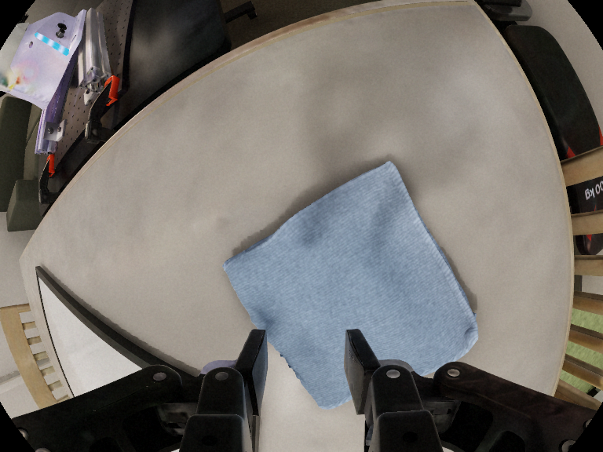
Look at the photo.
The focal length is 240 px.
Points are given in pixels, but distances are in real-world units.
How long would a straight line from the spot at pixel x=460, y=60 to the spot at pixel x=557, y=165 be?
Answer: ~4.9 in
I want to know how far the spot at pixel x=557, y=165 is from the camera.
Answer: ~4.6 in
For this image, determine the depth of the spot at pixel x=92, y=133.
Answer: ~8.3 in
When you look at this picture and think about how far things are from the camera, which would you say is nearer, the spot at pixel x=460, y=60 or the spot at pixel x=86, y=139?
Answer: the spot at pixel x=460, y=60
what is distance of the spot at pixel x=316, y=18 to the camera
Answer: ~6.1 in
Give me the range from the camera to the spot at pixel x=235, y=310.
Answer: ~7.4 in
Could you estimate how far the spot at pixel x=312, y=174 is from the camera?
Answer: ~6.5 in
